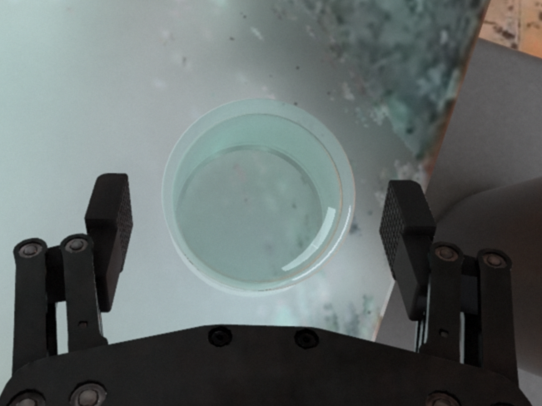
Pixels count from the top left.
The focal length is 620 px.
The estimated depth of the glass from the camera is 16.3 cm.
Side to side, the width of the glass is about 5.1 cm.
